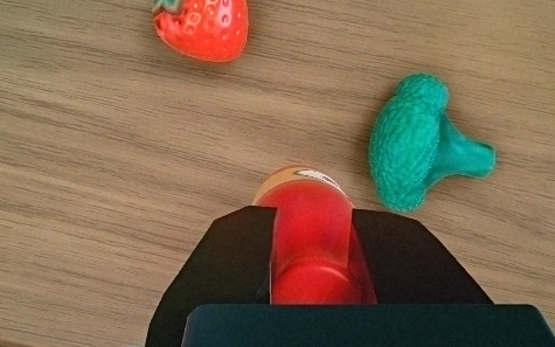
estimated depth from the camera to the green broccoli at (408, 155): 226 mm
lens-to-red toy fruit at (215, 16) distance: 213 mm
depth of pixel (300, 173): 165 mm
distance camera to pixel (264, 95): 254 mm
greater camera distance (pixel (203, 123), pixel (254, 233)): pixel (203, 123)
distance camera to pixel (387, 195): 239 mm
